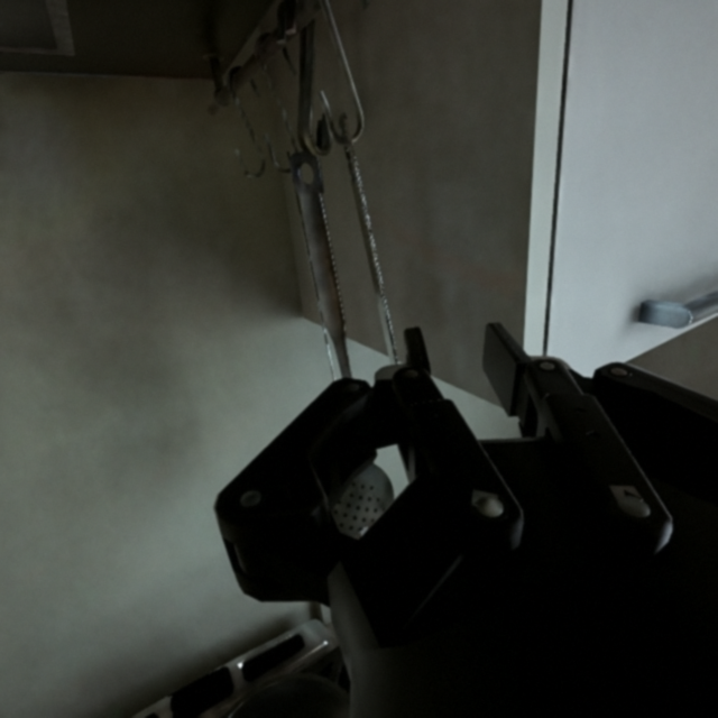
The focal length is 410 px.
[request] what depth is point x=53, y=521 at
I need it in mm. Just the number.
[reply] 434
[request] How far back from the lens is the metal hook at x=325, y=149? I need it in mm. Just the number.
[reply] 228
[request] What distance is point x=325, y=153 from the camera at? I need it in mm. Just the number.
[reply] 227
